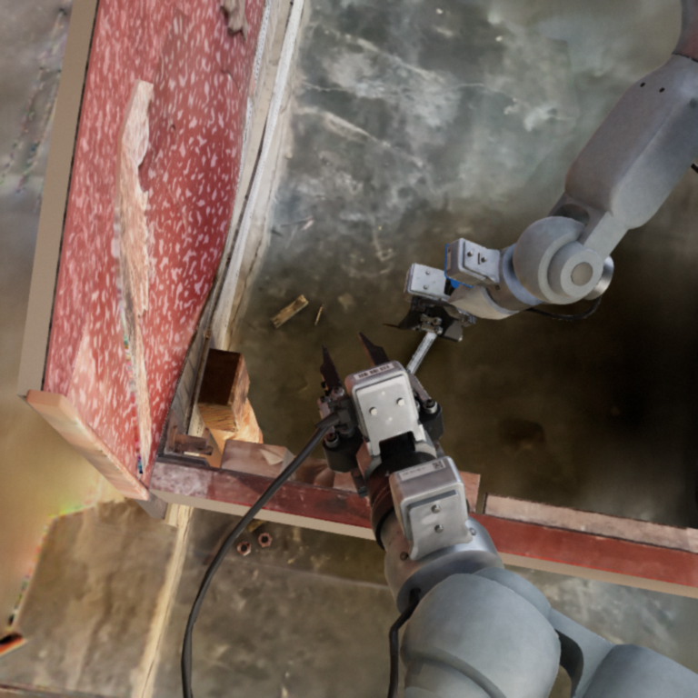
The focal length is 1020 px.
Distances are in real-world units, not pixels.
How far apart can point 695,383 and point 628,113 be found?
1.301 feet

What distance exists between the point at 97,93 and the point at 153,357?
271 millimetres

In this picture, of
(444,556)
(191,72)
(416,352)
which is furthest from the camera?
(416,352)

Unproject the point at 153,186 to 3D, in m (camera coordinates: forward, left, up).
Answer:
(0.780, 0.149, 0.124)

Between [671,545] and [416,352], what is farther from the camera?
[416,352]

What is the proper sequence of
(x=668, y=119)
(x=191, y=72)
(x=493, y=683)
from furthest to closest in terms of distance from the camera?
(x=668, y=119) → (x=191, y=72) → (x=493, y=683)

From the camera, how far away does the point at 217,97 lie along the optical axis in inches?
34.87

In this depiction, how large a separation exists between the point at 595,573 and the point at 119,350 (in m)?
0.45

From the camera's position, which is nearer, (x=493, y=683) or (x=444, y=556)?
(x=493, y=683)

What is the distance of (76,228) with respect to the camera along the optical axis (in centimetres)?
61.8

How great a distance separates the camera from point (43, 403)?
0.59 metres

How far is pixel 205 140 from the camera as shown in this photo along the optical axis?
87.2 cm

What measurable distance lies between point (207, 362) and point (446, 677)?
54.3 cm

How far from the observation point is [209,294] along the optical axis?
944mm

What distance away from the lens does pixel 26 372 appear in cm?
59.8

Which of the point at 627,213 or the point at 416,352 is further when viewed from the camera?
the point at 416,352

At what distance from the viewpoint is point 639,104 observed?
1090 mm

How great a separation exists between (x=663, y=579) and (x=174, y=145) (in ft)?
1.76

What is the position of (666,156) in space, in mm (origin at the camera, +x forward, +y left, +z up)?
(1069, -332, 201)

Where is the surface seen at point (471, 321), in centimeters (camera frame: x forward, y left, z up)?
(123.7, -14.8, 3.4)

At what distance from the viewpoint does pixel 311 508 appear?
2.882 ft

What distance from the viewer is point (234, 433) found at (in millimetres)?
1173

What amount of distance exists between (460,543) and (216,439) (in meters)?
0.61
